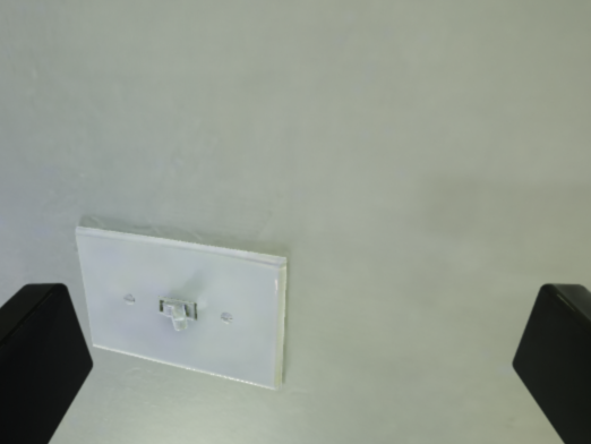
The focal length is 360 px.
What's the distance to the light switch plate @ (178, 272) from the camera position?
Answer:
19.1 centimeters
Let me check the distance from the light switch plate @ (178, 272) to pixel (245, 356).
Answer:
5.9 centimeters
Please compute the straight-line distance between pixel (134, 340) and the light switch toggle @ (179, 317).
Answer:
4.9 centimeters
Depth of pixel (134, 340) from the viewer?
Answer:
21.4 centimeters
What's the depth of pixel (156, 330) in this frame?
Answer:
20.8 centimeters
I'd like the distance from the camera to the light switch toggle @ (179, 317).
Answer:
18.8 centimeters
